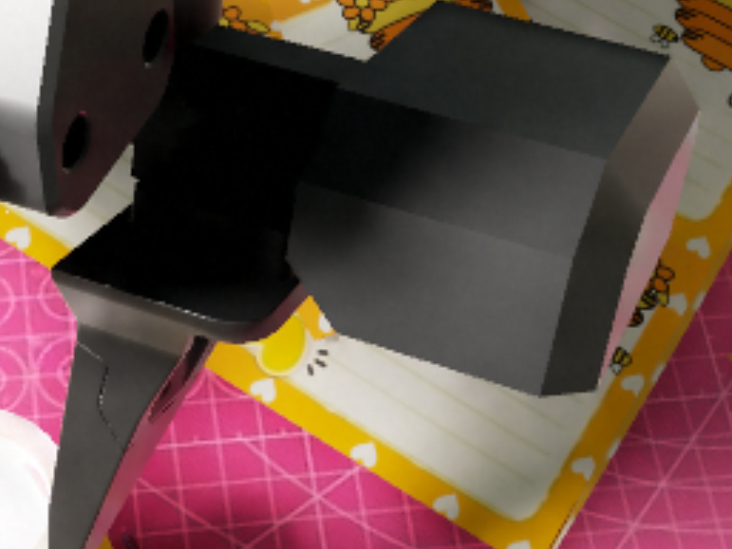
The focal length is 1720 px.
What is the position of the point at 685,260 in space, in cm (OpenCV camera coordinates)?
(7.8, -0.4, 43.2)

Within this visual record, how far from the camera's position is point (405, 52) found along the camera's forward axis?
0.223 meters

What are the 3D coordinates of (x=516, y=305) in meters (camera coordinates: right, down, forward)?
(0.017, 0.004, 0.201)

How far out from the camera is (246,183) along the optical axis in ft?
0.755

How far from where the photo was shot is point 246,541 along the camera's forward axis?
0.383 metres

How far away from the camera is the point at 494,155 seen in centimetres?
20.2

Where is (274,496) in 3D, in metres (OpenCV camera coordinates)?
(-0.021, 0.050, 0.389)

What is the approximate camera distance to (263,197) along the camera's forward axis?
23.0 cm

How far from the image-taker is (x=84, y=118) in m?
0.169

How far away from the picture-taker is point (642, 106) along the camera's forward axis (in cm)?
21.8

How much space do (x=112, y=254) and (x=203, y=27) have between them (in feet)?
0.111

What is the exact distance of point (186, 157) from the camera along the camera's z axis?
0.231m

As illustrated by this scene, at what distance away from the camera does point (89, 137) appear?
171mm
